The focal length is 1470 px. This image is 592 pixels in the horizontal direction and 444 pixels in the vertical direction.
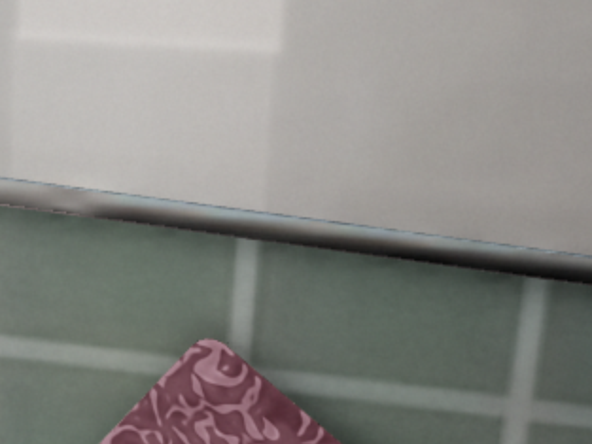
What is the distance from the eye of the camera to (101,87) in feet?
0.616

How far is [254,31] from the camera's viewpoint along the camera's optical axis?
18.5cm

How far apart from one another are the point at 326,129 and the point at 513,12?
0.087 ft

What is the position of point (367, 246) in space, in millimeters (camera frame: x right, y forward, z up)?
(9, 191, -3)

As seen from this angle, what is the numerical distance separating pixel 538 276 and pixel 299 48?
0.042 meters

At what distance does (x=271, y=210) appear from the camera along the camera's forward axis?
0.191m

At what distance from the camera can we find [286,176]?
0.190m

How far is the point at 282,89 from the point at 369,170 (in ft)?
0.050

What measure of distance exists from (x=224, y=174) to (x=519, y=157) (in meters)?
0.037

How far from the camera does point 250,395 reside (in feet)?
0.661

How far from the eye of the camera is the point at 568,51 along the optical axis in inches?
7.25

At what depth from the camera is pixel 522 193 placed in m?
0.189

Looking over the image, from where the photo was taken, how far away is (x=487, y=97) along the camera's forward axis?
0.186 meters

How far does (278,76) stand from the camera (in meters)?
0.186

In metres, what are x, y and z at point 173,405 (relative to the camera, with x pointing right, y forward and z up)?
(-0.017, 0.203, -0.025)

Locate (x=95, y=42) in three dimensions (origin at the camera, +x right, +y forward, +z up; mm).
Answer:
(-25, 186, 23)
